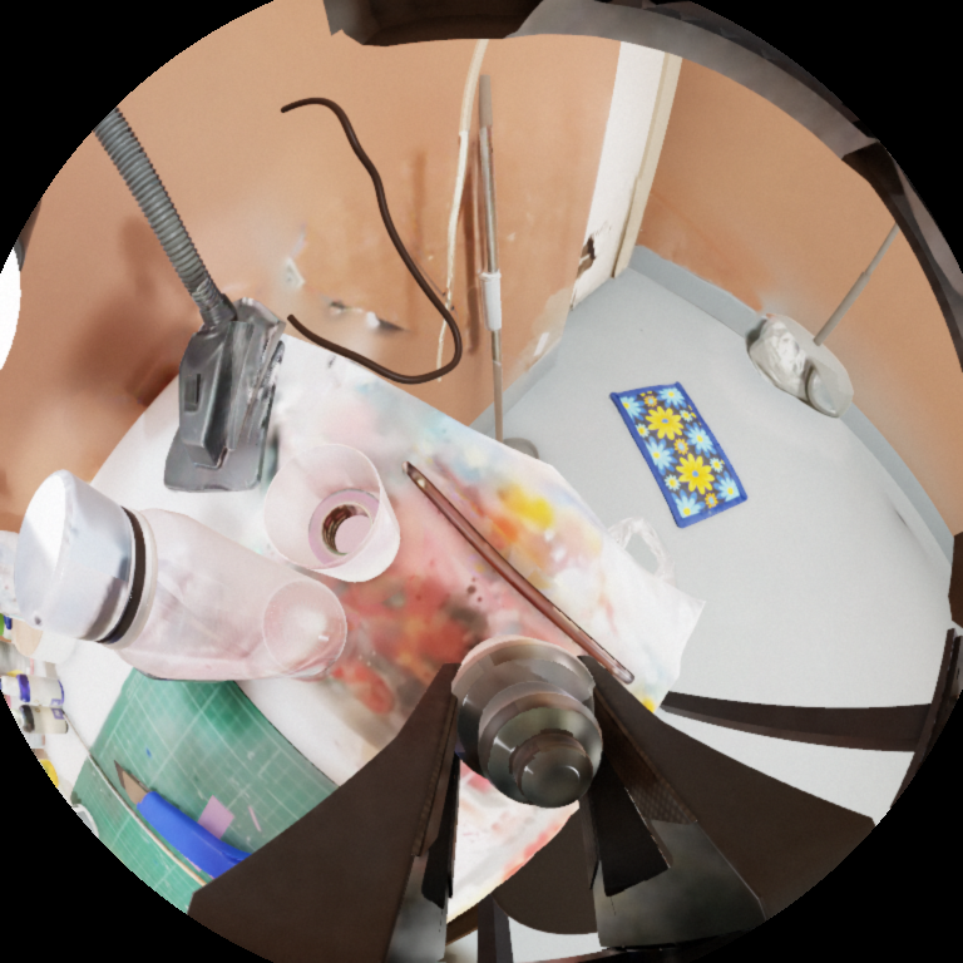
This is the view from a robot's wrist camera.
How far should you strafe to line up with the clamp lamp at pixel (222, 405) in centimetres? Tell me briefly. 17.4cm to the left, approximately.
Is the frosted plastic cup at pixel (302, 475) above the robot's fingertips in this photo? Yes.
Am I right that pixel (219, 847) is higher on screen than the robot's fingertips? No.
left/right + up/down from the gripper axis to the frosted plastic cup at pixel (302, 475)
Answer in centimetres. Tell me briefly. Move 9.4cm to the left and 2.8cm up.
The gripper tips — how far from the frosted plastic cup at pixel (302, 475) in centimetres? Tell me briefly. 13.1cm, roughly.
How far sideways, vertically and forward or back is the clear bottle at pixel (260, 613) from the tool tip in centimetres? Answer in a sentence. The clear bottle at pixel (260, 613) is 8.0cm to the left, 0.5cm up and 1.2cm forward.
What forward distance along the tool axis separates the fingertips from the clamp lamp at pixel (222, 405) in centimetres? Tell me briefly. 12.6cm.
